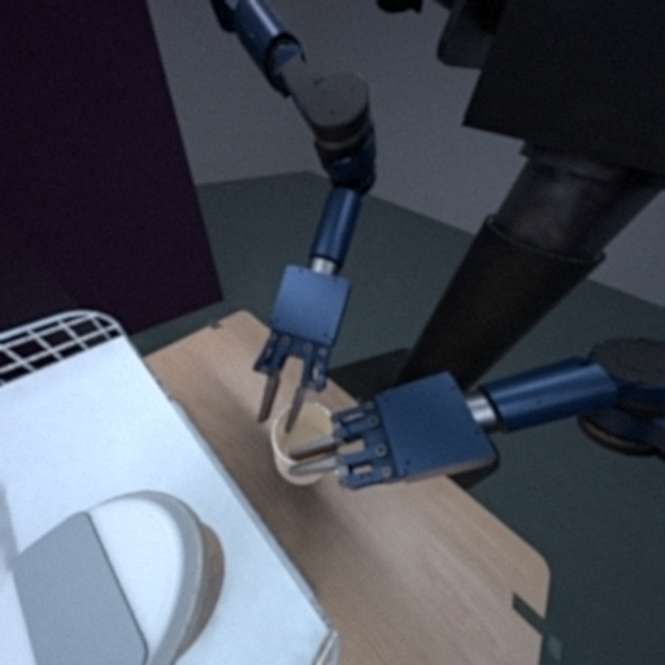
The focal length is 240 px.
Could you tell me how far apart the point at <61, 544> and the point at <125, 656> really are? Measure in millimetres. Digits only.
52

Could you tell me how far apart the point at <147, 503> and the point at <613, 385> really are? Measure in millimetres. Digits only.
330

Could you tell me how far apart the point at <411, 368> and the point at <498, 94> really are? Measure in millimetres. Digits only.
463

Find out if the point at <411, 368> is farther than 1000 mm from the camera
Answer yes or no.
No

From this vantage point, how far off is the point at <147, 503>? Measure in millimetres. Digits only.
118

What depth would a depth sensor at the camera report for the point at <613, 385>? Measure in millimetres. Digits only.
191

In this photo, does the point at <604, 164> lie less than 94 mm from the point the shot was taken from? Answer yes or no.
No

